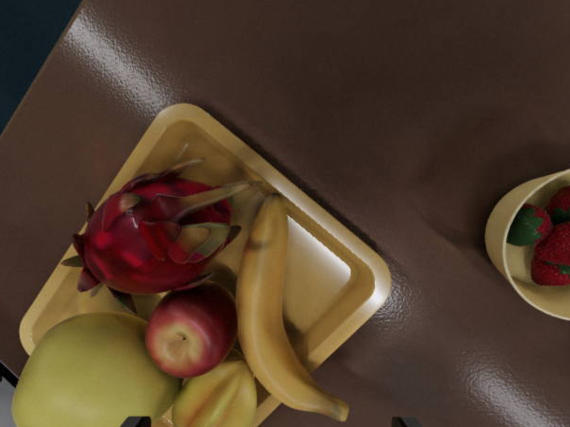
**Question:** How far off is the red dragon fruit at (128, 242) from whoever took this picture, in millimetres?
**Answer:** about 191 millimetres

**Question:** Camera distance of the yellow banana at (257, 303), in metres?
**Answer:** about 0.244 metres

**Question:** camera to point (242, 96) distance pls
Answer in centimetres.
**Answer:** about 26.9 centimetres

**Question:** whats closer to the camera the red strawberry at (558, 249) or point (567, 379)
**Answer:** the red strawberry at (558, 249)

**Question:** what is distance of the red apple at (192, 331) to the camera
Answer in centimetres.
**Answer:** about 22.4 centimetres

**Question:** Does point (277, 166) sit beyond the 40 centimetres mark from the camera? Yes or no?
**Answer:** no

